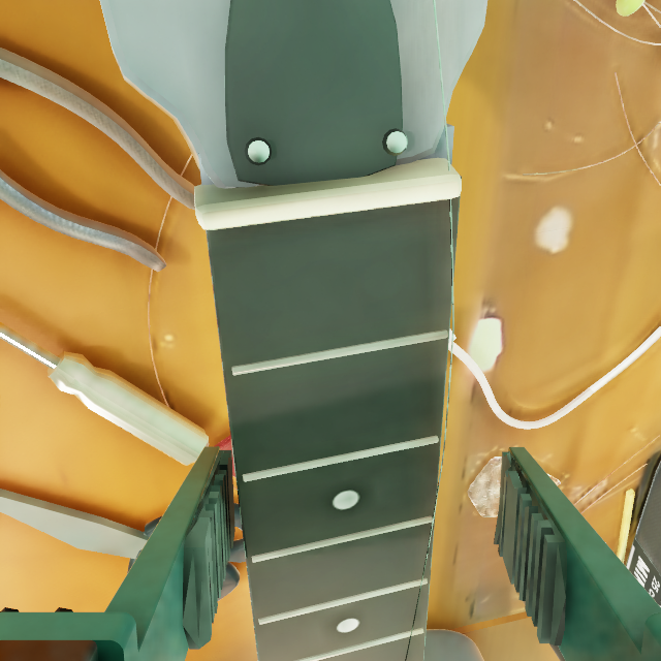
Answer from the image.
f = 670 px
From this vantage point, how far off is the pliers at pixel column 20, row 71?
Its depth is about 181 mm.
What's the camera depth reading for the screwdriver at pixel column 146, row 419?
249 mm, roughly.
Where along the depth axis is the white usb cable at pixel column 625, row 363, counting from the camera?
Roughly 314 mm.
